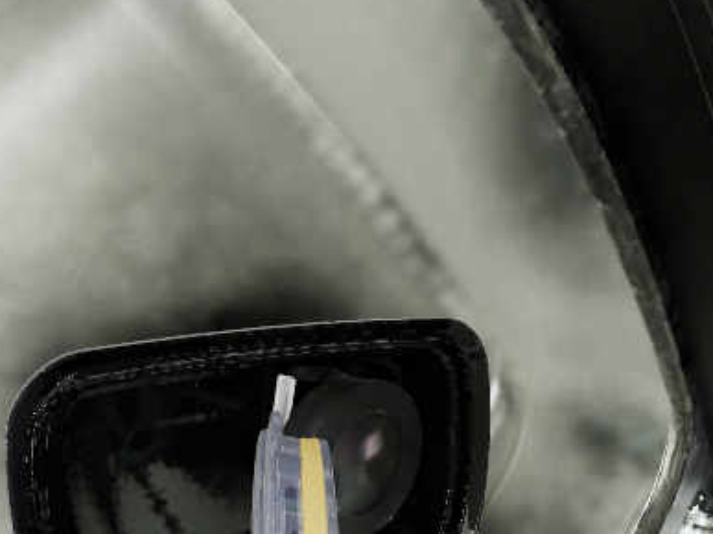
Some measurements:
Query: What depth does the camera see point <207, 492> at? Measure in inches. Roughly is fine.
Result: Depth: 9 inches.
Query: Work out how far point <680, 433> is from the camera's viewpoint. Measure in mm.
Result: Its depth is about 229 millimeters.
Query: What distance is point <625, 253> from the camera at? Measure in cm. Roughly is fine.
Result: It's 18 centimeters away.
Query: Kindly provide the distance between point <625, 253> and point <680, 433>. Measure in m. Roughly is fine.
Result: Looks like 0.12 meters.
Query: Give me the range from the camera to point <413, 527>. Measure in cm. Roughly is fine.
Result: Around 28 centimeters.
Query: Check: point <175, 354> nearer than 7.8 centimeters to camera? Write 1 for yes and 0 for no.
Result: 0
